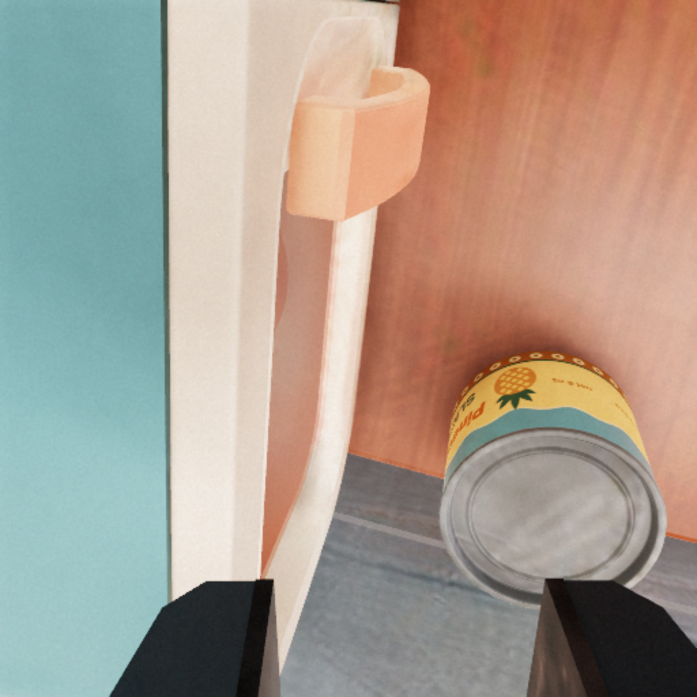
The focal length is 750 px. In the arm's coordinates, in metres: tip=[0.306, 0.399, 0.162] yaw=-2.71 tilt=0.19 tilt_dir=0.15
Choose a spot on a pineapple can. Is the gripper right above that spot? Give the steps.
Pineapple can: at (576, 505)
Going straight down, the gripper lands at: (465, 236)
Gap right in the picture ≈ 0.038 m
Gap up in the picture ≈ -0.065 m
Picture right, in the arm's axes = (cos(yaw), sin(yaw)) = (cos(-2.71), sin(-2.71)) = (-0.908, -0.418)
Picture up, in the arm's axes = (-sin(yaw), cos(yaw)) = (0.418, -0.908)
Move = gap right × picture right + gap up × picture up = 0.038 × (-0.908, -0.418) + (-0.065) × (0.418, -0.908) = (-0.062, 0.043) m
Goal = tip + move = (0.306, 0.399) + (-0.062, 0.043) = (0.244, 0.442) m
Length of the move = √((-0.062)² + 0.043²) = 0.075 m
Lined up (within 0.02 m)? 0.075 ≥ 0.02, so no
